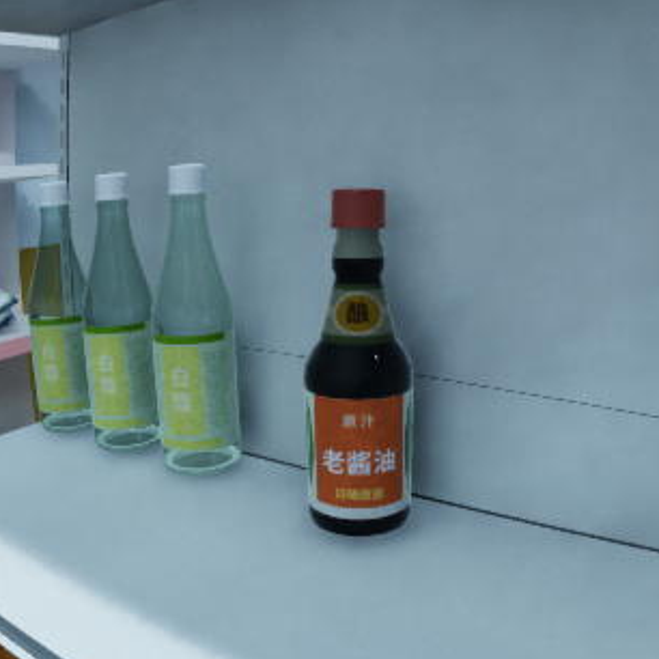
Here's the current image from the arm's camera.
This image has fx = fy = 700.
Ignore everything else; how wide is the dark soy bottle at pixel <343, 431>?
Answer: Roughly 67 mm.
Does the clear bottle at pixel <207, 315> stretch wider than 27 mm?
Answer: Yes
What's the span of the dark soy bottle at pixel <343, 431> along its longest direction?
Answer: Roughly 191 mm.
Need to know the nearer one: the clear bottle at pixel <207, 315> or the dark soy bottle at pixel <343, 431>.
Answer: The dark soy bottle is nearer.
